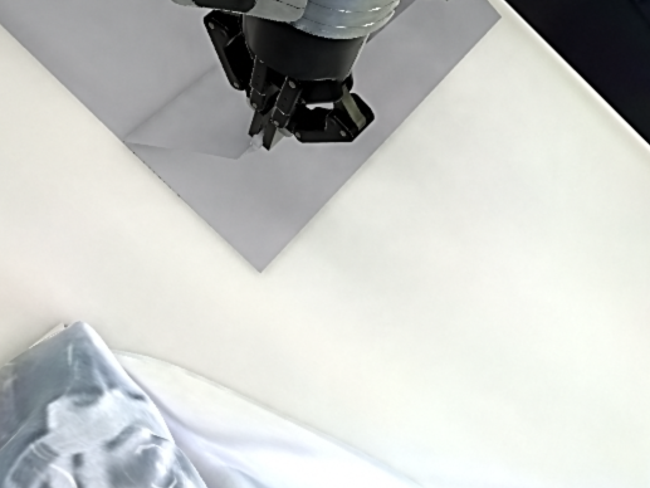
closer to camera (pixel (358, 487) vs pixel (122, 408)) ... pixel (122, 408)
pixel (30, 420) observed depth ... 52.2 centimetres
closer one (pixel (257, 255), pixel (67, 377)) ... pixel (67, 377)
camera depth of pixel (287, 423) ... 64.6 centimetres
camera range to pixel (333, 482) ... 63.8 centimetres
